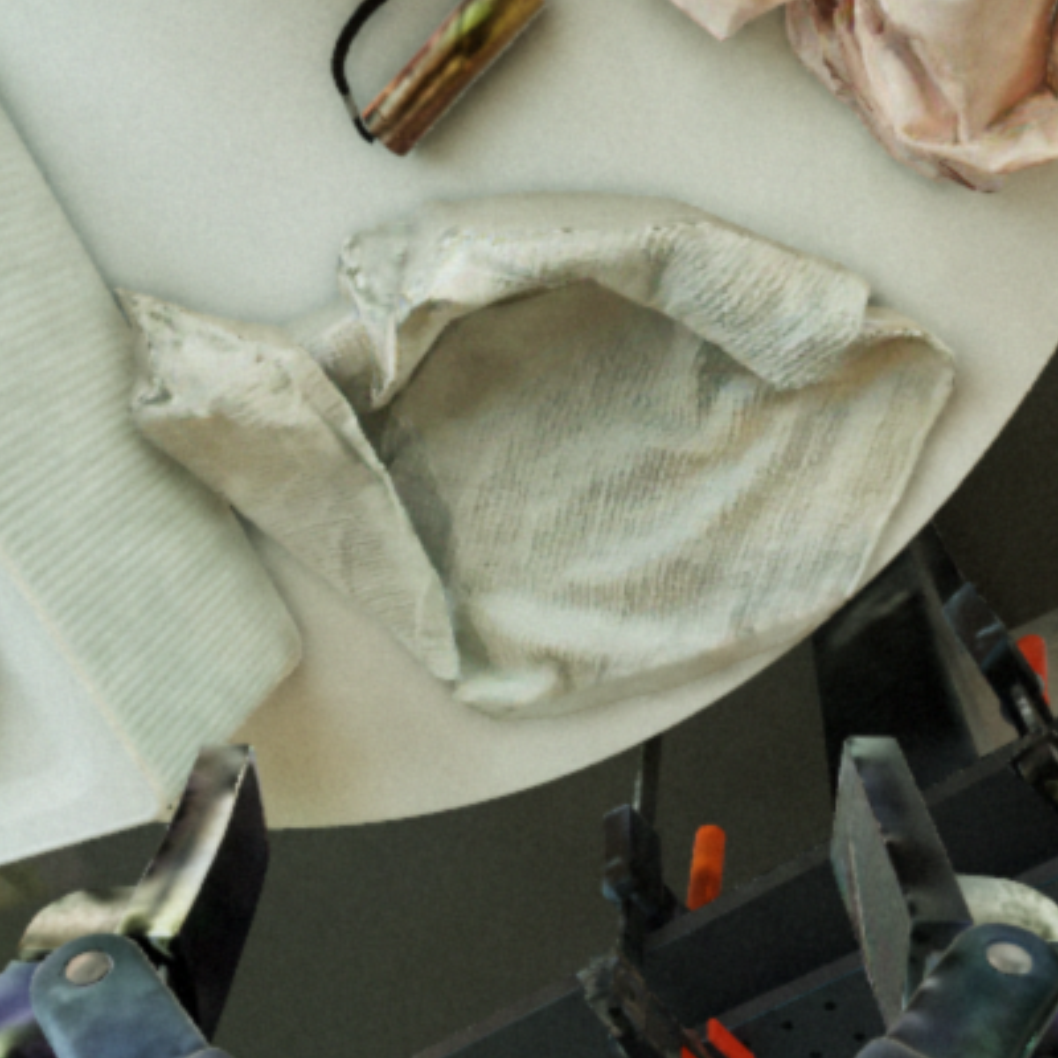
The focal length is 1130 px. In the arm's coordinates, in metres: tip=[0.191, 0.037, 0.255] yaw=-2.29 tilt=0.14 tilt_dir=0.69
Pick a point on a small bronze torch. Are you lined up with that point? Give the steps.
Small bronze torch: pixel (421, 91)
Spot straight below the gripper: (658, 277)
Offset right in the image ~ -0.105 m
Offset up in the image ~ 0.068 m
Image right, in the arm's axes = (cos(yaw), sin(yaw)) = (cos(-2.29), sin(-2.29)) = (-0.659, -0.752)
Image up, in the arm's axes = (-sin(yaw), cos(yaw)) = (0.752, -0.659)
Move = offset right * image right + offset up * image up = -0.105 * (-0.659, -0.752) + 0.068 * (0.752, -0.659) = (0.120, 0.034) m
Goal = tip + move = (0.191, 0.037) + (0.120, 0.034) = (0.311, 0.071) m
Length of the move = sqrt(0.120**2 + 0.034**2) = 0.125 m
Lined up (within 0.02 m)? 0.125 >= 0.02, so no
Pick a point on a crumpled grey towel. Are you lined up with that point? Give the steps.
Crumpled grey towel: pixel (625, 419)
Spot straight below the gripper: (658, 277)
Offset right in the image ~ -0.014 m
Offset up in the image ~ -0.078 m
Image right, in the arm's axes = (cos(yaw), sin(yaw)) = (cos(-2.29), sin(-2.29)) = (-0.659, -0.752)
Image up, in the arm's axes = (-sin(yaw), cos(yaw)) = (0.752, -0.659)
Move = offset right * image right + offset up * image up = -0.014 * (-0.659, -0.752) + (-0.078) * (0.752, -0.659) = (-0.049, 0.062) m
Goal = tip + move = (0.191, 0.037) + (-0.049, 0.062) = (0.142, 0.099) m
Length of the move = sqrt((-0.049)**2 + 0.062**2) = 0.079 m
Lined up (within 0.02 m)? 0.079 >= 0.02, so no
